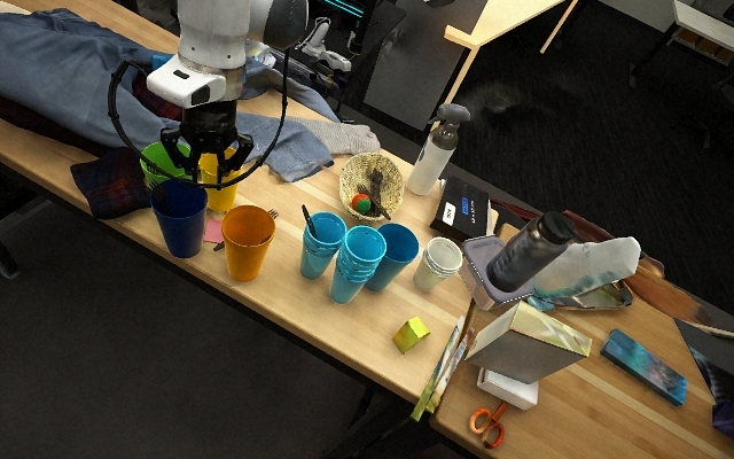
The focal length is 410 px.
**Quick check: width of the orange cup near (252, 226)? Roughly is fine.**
3 inches

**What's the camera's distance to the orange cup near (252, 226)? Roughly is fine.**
31 inches

